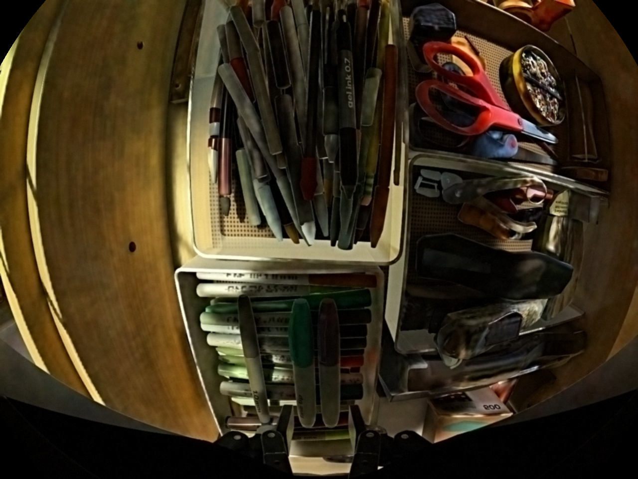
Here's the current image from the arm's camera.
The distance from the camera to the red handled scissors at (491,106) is 14.9 centimetres.
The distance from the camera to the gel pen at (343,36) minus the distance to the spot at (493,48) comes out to -2.9 centimetres.
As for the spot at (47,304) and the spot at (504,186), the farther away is the spot at (504,186).
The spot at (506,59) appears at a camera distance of 15.5 centimetres.
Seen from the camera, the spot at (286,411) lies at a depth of 13.9 centimetres.
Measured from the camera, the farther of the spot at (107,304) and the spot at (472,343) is the spot at (472,343).
